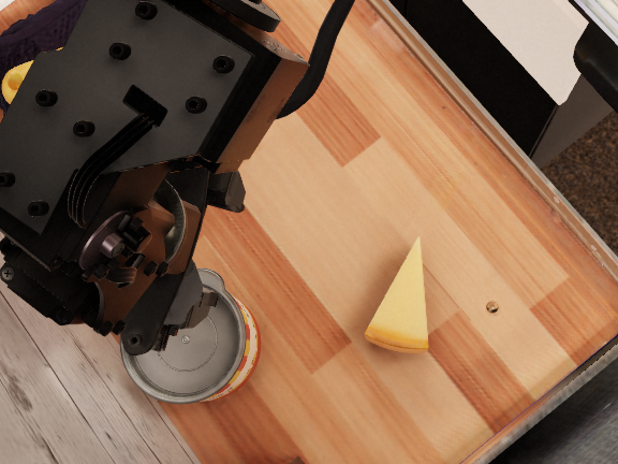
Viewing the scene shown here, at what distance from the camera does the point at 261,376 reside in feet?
1.50

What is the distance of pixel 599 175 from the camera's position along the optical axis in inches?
38.91

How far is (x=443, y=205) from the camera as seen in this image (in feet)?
1.53

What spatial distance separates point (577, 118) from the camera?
0.78m

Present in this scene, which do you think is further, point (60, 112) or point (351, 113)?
point (351, 113)

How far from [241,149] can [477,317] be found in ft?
0.91

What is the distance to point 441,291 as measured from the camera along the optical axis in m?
0.46

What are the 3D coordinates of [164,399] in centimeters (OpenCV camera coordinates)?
(-7.2, 8.4, 40.7)

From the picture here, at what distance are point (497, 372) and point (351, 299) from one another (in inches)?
3.58

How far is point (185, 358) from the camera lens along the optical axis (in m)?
0.42

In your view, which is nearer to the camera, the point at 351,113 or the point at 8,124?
the point at 8,124

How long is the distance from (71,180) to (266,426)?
0.28m

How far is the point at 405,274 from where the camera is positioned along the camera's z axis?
1.392ft

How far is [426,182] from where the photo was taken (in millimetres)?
470

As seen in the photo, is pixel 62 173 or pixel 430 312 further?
pixel 430 312

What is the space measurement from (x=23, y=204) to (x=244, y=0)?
0.08 m

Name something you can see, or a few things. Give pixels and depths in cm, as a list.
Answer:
- yellow cheese wedge (407, 328): 41.8 cm

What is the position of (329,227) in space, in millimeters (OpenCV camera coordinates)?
(12, -3, 471)
